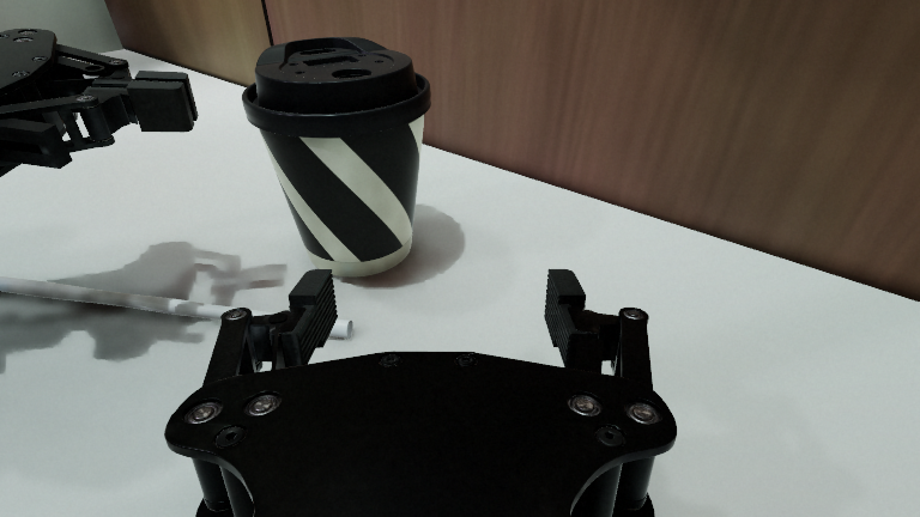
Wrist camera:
Q: Where does the surface at (775, 425) sit relative to the end effector, in its frame, along all three axes? I need it in centimeters.
A: 13.7 to the right, then 6.7 down, then 1.2 forward
Q: Which way should you move, and how far in each direction, so you point directly at the surface at (86, 330)? I need it in centimeters.
A: 17.3 to the left, then 4.8 down
Q: Must the jaws be moved left so they line up with the long thin white tube at (56, 290)? True or false?
A: true
Q: What distance is the surface at (11, 204) from the robot's fingertips? I need it in centimeters. Leave out the unit.
A: 34.1
